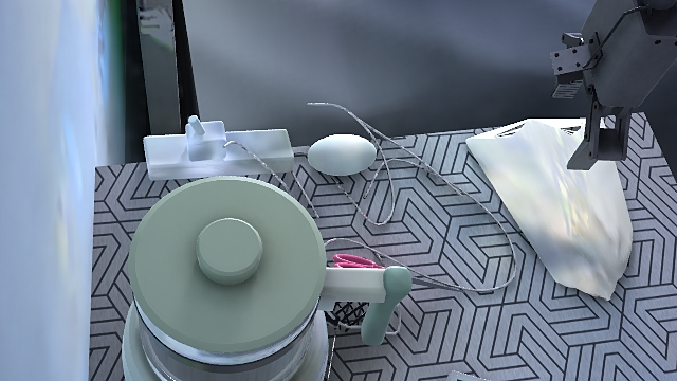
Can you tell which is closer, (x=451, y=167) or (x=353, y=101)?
(x=451, y=167)

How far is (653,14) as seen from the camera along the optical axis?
0.646m

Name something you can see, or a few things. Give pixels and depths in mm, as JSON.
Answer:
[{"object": "white packaging", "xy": [541, 188], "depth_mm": 901}, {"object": "white computer mouse", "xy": [335, 162], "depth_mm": 869}]

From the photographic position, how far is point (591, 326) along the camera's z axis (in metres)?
0.833

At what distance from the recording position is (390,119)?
1.203 metres

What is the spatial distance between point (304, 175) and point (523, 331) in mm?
289

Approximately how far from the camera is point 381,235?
858mm

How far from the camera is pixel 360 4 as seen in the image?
1.297 metres

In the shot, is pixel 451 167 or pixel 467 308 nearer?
pixel 467 308

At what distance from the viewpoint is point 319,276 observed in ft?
1.881

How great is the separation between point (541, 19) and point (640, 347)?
24.16 inches

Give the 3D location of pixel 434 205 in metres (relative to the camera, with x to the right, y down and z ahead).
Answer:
(0.107, 0.017, 0.887)

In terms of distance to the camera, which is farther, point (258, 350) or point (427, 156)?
point (427, 156)

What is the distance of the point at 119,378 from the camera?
2.432 ft

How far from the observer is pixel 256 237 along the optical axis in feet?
1.846

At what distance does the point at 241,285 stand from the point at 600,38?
15.55 inches

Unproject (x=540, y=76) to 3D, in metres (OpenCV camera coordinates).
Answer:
(0.306, -0.173, 1.205)

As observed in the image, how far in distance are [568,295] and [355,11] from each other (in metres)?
0.637
